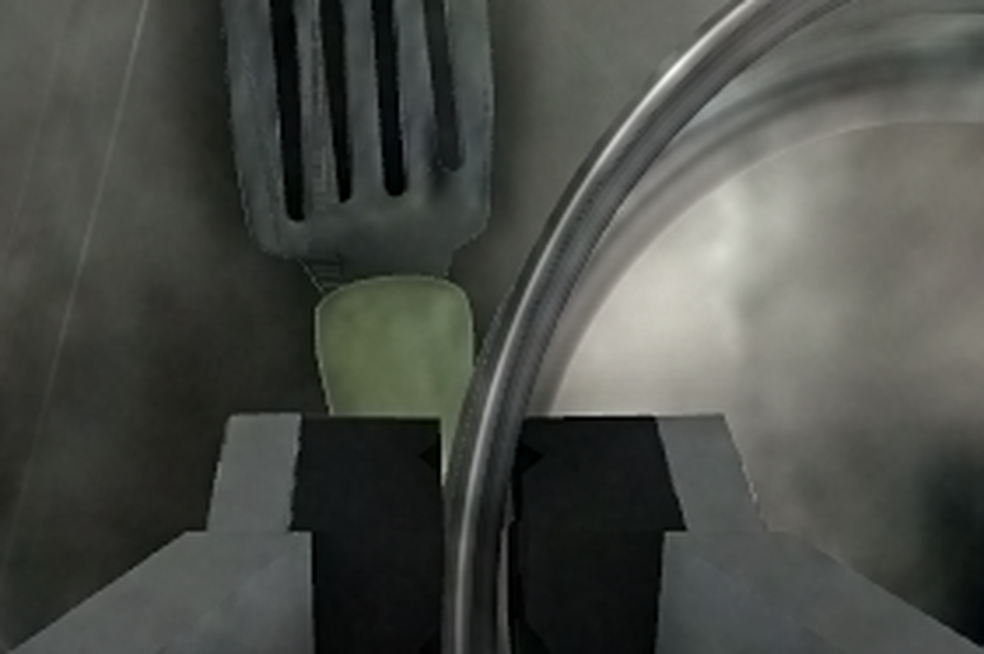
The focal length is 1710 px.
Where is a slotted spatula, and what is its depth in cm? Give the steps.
Position in the image: (397, 333)
Endpoints: (245, 208), (490, 191)
Span in pixels = sqrt((490 - 245)**2 + (208 - 191)**2) = 246 px
Physical span ~ 3.0 cm
Distance from the camera = focal length * physical span / span in pixels = 1710 * 3.0 / 246 = 20.9 cm
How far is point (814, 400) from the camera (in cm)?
14.0
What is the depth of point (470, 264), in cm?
21.7
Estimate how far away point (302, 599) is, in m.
0.103
